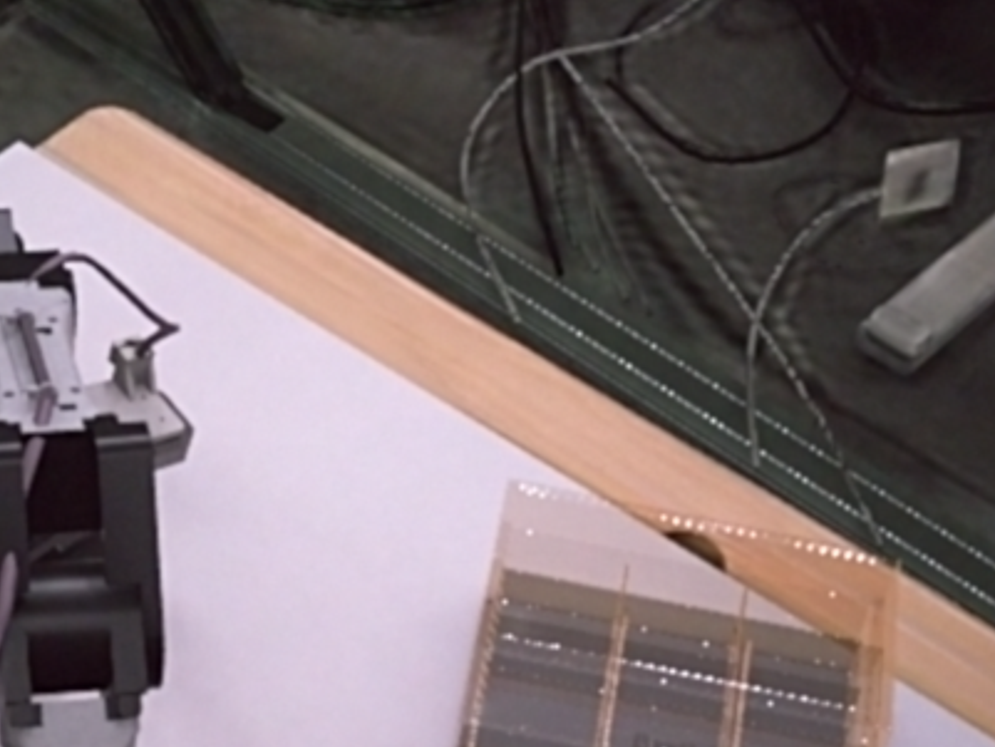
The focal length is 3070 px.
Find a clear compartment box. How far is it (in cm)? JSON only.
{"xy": [586, 594], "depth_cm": 171.6}
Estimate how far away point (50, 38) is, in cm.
325.2
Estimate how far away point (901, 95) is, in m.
3.276
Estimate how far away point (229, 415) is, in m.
1.940
